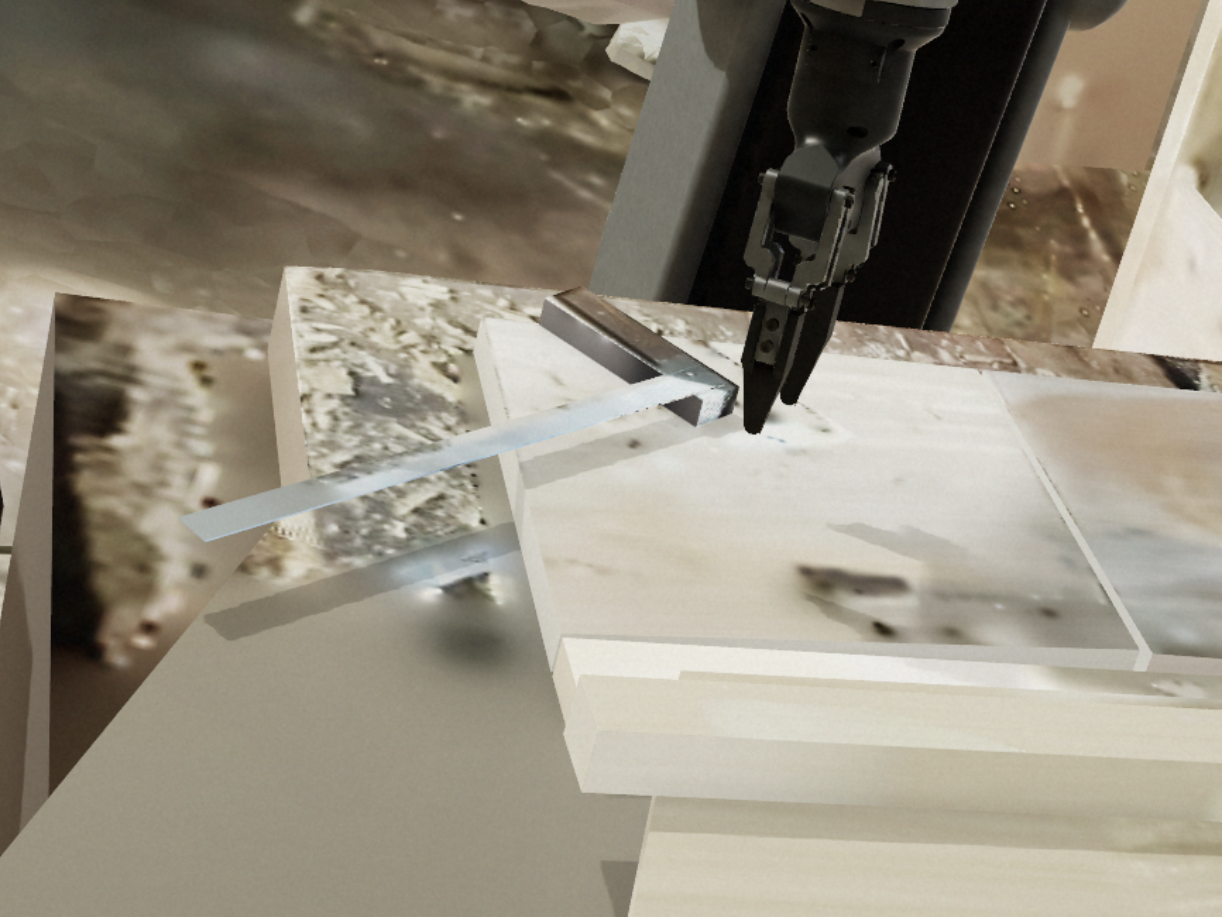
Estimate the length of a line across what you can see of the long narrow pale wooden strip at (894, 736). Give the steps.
Real span: about 4.6 cm
Edge pixels: (890, 806), (897, 691)
Span in pixels = sqrt((897 - 890)^2 + (806 - 691)^2) = 115 px
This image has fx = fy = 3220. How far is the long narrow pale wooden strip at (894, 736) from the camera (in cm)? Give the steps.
Depth = focal length * real span / span in pixels = 3220 * 4.6 / 115 = 128.8 cm
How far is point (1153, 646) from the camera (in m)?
1.442
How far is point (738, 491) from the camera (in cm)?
148.7
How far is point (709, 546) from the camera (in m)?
1.439
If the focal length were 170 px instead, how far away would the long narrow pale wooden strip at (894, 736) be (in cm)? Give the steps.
Depth = focal length * real span / span in pixels = 170 * 4.6 / 115 = 6.8 cm
